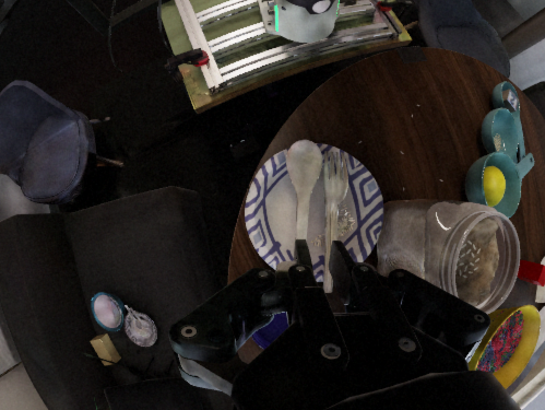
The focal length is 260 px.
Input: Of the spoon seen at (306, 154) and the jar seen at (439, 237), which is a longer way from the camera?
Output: The spoon
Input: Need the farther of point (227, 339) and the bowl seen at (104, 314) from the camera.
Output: The bowl seen at (104, 314)
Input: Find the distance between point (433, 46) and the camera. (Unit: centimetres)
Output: 93.8 cm
